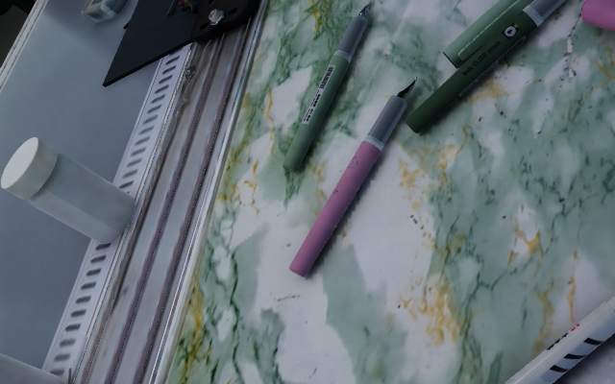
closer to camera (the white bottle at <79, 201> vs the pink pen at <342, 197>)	The pink pen.
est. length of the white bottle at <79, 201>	6.7 centimetres.
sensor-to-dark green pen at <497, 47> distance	35.1 centimetres.
